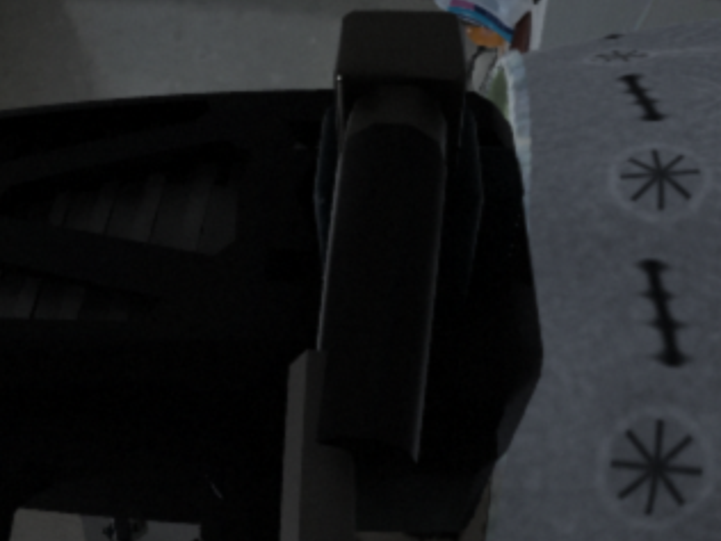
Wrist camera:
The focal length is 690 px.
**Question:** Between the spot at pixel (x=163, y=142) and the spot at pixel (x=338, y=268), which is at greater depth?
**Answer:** spot at pixel (x=163, y=142)

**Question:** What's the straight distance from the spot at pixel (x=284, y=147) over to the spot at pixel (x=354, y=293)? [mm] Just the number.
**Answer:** 36

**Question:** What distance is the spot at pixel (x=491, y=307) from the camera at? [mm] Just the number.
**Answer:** 50

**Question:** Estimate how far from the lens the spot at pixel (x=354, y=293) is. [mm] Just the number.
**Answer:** 27

